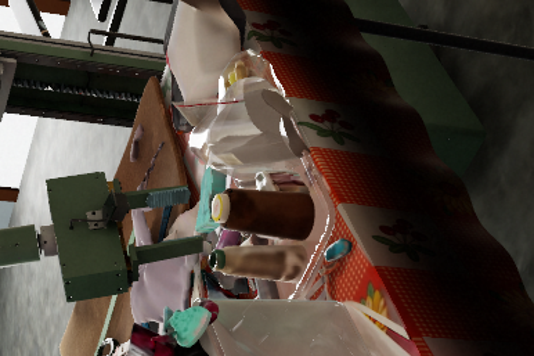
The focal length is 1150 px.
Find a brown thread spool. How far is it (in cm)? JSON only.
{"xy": [284, 219], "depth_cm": 132.9}
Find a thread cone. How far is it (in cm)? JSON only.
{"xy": [262, 265], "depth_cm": 133.4}
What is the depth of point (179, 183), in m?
1.684
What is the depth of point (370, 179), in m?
1.356
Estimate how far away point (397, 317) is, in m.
1.178
